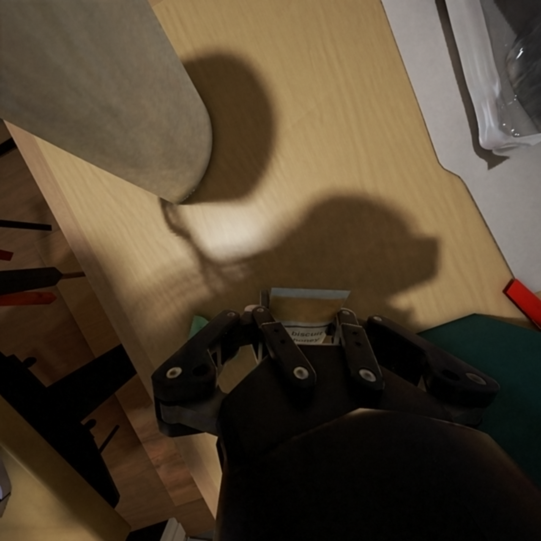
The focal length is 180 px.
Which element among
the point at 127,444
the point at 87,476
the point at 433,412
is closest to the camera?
the point at 433,412

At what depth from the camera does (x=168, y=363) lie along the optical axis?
7.5cm

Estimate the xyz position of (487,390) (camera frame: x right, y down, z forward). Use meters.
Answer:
(0.084, 0.046, 0.071)

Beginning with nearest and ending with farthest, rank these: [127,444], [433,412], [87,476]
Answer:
[433,412]
[87,476]
[127,444]

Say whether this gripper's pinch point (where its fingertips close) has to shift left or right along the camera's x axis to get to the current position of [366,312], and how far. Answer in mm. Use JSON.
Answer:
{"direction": "right", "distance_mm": 82}

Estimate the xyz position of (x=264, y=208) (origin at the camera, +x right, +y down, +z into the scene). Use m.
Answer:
(-0.006, -0.064, 0.190)

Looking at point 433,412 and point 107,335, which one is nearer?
point 433,412

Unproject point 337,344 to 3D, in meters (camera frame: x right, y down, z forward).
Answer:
(0.036, 0.040, 0.099)

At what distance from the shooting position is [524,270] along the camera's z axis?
0.600 ft

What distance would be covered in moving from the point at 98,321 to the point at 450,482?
144.8cm

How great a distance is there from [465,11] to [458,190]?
0.139 m

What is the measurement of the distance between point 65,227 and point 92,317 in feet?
3.902

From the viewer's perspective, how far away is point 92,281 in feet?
0.679

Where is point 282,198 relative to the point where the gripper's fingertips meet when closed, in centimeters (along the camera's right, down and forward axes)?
(-0.8, -10.0, 1.6)

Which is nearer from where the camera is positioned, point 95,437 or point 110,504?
point 110,504

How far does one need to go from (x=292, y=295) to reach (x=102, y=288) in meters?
0.222

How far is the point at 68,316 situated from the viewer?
1.050m

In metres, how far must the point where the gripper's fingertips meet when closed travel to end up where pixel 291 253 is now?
0.050

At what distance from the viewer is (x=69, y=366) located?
1.082 meters

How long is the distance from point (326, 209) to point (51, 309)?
1586 millimetres

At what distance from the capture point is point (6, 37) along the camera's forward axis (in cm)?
5.8

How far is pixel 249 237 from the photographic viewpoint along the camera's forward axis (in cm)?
19.3

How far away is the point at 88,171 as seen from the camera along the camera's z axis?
194 millimetres

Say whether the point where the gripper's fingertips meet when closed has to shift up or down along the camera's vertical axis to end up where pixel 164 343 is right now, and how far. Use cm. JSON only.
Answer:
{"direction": "down", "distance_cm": 5.6}

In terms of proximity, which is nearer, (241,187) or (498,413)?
(498,413)

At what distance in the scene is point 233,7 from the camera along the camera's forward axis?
0.172 metres

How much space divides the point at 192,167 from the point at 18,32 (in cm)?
10.8
